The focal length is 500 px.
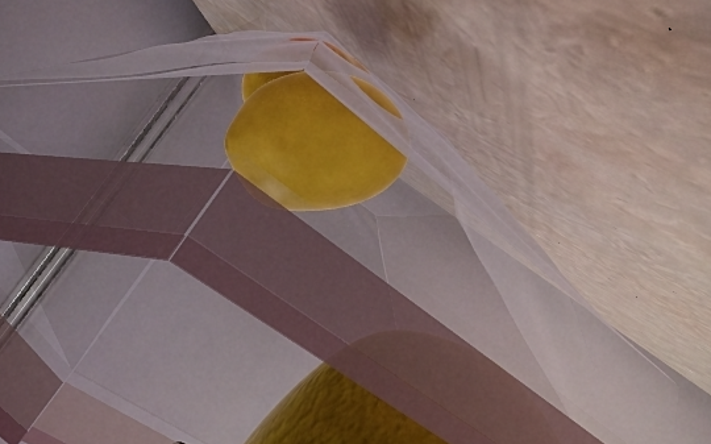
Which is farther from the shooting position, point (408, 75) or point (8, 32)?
point (8, 32)

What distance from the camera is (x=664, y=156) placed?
230mm

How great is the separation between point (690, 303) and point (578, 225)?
99 millimetres

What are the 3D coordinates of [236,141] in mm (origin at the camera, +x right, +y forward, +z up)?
(-48, 200, 32)

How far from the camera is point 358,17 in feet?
1.023

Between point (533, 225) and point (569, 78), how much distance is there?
0.837 ft

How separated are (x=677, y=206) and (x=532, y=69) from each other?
10.8 centimetres

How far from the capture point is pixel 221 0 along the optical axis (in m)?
0.477

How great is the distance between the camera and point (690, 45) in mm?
166

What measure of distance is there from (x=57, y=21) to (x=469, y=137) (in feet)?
1.491

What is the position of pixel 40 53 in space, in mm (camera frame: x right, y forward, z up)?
(-337, 532, 180)

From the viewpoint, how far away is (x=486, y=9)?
0.220 m

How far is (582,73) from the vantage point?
8.48 inches

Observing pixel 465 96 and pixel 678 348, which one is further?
pixel 678 348

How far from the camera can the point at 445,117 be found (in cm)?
36.6

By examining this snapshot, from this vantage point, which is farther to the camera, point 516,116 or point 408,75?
point 408,75

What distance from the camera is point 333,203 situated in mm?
223
